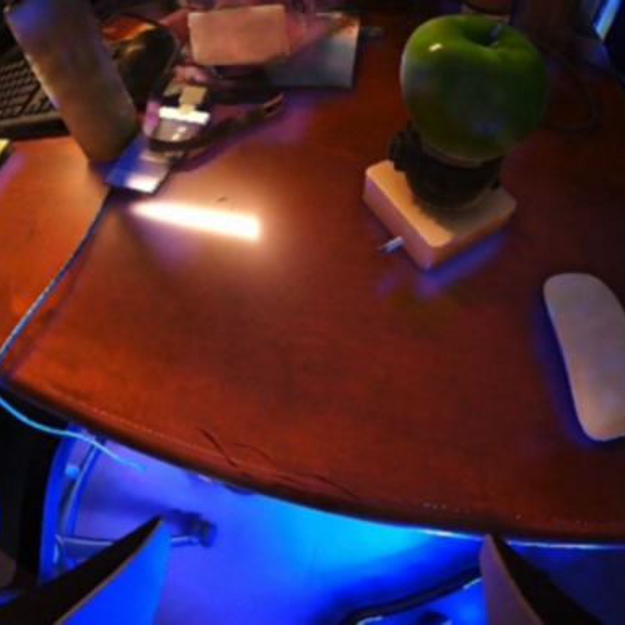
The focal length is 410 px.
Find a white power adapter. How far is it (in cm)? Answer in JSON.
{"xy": [383, 191], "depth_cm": 25.6}
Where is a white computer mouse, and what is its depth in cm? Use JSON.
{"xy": [601, 407], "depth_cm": 20.8}
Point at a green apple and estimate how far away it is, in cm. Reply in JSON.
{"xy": [472, 77], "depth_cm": 15.4}
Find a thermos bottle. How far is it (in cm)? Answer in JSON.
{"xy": [61, 31], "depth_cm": 19.9}
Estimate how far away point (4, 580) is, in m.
0.387
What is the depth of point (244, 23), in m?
0.303
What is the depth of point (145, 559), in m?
0.078
